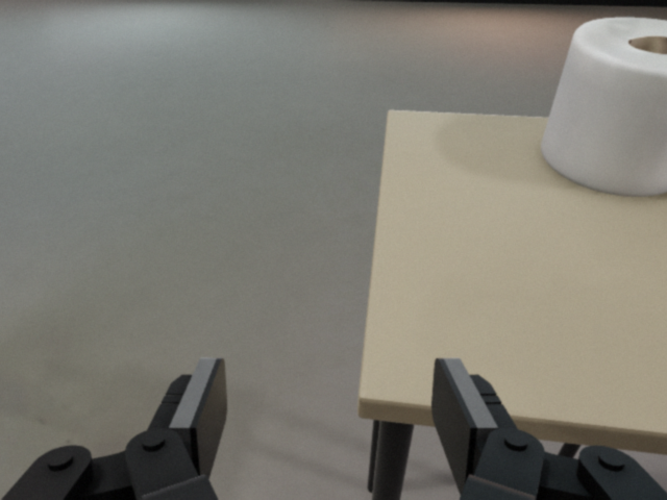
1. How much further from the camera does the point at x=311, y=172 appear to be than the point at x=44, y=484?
1.83 m
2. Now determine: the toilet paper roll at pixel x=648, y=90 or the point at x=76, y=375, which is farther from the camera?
the point at x=76, y=375
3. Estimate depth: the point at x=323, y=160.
1.99 m
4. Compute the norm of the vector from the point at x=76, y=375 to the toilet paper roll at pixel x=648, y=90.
1.28 m
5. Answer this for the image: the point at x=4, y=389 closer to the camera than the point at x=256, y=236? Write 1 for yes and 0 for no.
1
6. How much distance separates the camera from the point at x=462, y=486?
0.13 m
